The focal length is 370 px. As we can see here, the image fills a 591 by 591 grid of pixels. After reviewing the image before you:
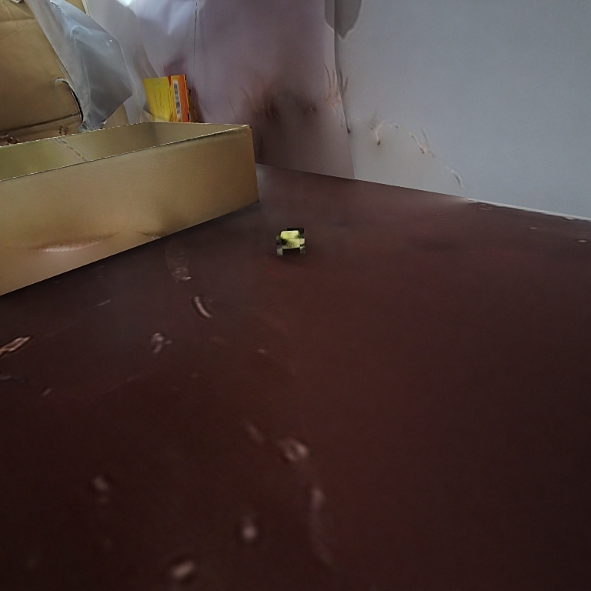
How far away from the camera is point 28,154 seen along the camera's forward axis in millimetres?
299

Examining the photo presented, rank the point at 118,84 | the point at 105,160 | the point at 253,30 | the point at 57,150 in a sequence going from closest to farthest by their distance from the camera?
the point at 105,160 < the point at 57,150 < the point at 253,30 < the point at 118,84

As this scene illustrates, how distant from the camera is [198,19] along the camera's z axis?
14.96 inches

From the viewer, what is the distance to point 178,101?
45.2 centimetres

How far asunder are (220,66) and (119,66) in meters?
0.238

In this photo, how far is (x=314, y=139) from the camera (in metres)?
0.344

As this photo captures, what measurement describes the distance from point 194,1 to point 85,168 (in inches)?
11.70

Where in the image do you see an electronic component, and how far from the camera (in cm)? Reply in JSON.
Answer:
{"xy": [287, 237], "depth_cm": 19.8}

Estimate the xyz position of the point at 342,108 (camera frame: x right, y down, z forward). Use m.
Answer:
(0.039, -0.155, 0.307)

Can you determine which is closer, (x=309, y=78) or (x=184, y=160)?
(x=184, y=160)

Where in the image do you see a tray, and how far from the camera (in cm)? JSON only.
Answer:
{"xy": [43, 212], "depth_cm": 18.5}

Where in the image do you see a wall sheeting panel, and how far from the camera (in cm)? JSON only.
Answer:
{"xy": [305, 38], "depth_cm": 30.3}

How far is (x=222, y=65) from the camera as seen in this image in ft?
1.269

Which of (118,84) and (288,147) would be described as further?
(118,84)

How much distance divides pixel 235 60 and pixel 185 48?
8.3cm

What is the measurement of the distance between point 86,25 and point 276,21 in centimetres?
33.0

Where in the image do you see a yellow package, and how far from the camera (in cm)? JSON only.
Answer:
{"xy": [171, 105], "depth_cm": 47.4}

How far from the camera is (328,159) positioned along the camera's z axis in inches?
13.43

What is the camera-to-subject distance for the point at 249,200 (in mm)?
271

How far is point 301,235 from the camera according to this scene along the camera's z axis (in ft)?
0.665

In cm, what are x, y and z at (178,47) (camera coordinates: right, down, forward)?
(-13.1, -27.9, 41.5)
